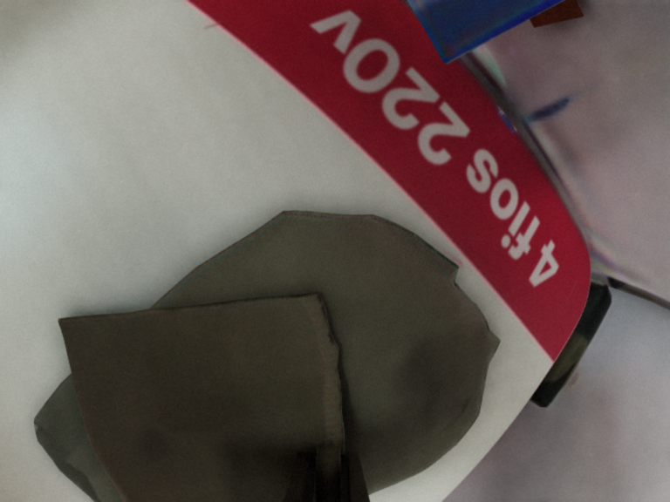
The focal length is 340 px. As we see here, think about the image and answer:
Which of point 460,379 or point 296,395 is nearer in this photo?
point 296,395

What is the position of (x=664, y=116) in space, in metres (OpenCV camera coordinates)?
(0.110, -0.045, 0.070)

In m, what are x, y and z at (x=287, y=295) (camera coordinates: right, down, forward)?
(-0.016, 0.015, 0.115)

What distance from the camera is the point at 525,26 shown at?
93 millimetres

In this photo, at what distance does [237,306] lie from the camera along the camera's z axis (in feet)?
0.360

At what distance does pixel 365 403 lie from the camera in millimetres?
131

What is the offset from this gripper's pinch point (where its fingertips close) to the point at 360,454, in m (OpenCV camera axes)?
(0.014, 0.002, 0.019)

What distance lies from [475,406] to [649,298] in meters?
0.146

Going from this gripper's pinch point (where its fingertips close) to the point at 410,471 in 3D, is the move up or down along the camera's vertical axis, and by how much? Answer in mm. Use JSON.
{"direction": "down", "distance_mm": 21}

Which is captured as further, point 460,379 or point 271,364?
point 460,379

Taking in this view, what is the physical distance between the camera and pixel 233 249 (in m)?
0.109

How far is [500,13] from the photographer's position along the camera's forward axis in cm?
3.2

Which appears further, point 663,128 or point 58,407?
point 58,407

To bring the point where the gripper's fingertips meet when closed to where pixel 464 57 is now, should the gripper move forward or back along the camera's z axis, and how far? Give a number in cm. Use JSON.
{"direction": "forward", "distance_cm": 2.4}

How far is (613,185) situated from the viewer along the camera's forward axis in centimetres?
12.2

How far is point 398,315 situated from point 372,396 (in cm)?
3.6

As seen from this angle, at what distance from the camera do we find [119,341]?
0.099 meters

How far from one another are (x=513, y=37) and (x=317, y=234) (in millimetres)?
108

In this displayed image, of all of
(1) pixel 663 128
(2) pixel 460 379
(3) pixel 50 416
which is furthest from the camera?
(2) pixel 460 379

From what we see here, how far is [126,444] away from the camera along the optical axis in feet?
0.328

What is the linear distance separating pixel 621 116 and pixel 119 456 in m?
0.229

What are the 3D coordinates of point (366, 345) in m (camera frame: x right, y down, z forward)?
(0.012, 0.036, 0.127)

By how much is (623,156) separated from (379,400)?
5.74 inches

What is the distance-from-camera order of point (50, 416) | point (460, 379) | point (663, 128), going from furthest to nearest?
point (460, 379) → point (50, 416) → point (663, 128)

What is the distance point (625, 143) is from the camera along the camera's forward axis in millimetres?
96

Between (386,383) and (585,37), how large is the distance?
0.489 ft

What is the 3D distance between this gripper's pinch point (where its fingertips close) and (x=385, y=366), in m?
0.051
